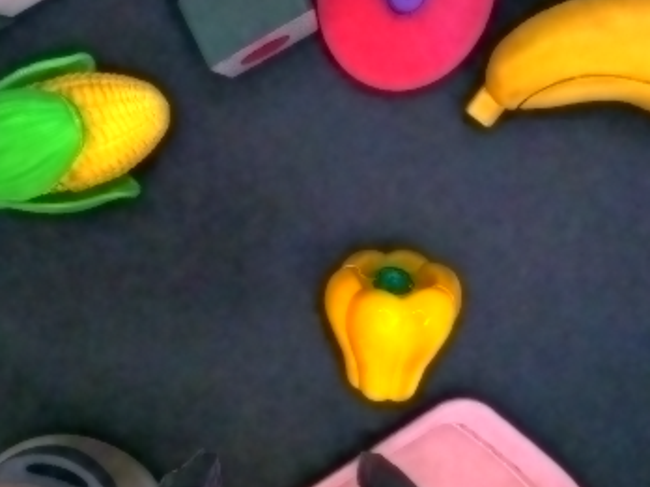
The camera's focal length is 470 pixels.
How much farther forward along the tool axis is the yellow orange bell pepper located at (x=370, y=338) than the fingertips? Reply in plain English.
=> Something like 3.7 cm.
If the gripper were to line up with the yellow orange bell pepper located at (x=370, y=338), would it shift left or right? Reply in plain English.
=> Should be right.
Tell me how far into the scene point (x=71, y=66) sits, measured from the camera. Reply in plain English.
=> Estimated at 17.1 cm.
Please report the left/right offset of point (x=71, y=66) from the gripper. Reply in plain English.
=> 7.9 cm left or so.
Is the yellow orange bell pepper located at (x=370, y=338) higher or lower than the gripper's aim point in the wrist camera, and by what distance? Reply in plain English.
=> Estimate: 2.5 cm up.
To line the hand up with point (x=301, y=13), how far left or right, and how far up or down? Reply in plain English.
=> It needs 0.4 cm right and 12.7 cm up.
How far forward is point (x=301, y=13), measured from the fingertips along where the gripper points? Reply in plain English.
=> 4.8 cm more.
